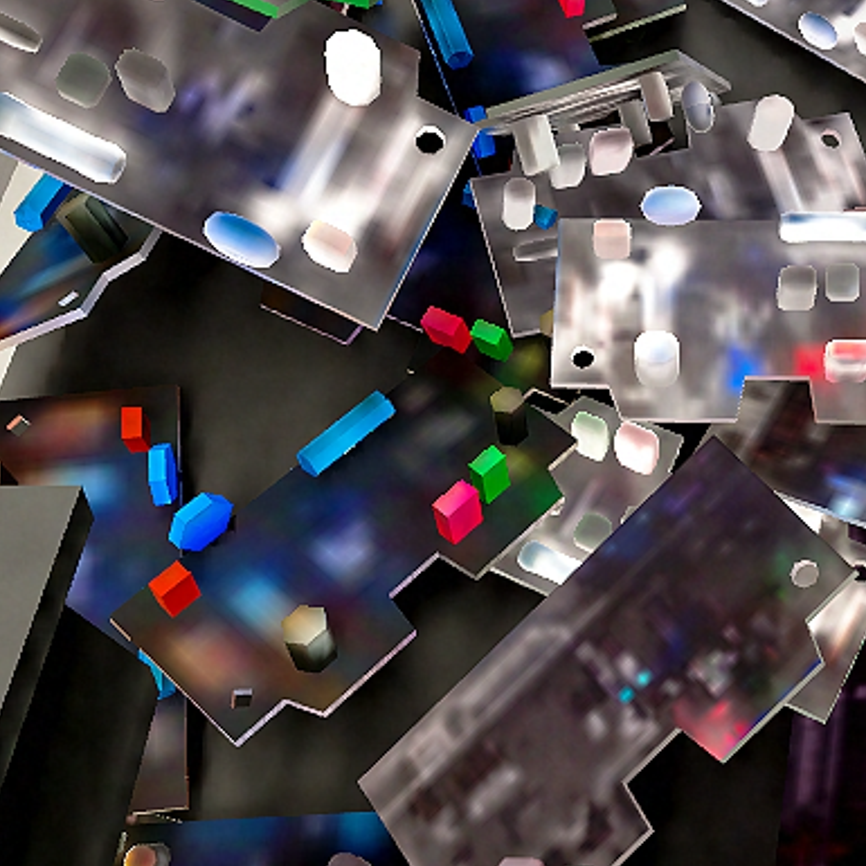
In the left-right direction, how far is the loose circuit board at (298, 201) from the fingers?
Left: 4.0 centimetres
Looking at this frame, how far are the fingertips from the spot at (842, 39)?
Approximately 25.9 centimetres
Does reaching the spot at (433, 84) mean moving the hand left or right?
Left
If the end effector travels 21 centimetres straight along where it's pointed, does it stop short of the loose circuit board at (298, 201)?
No
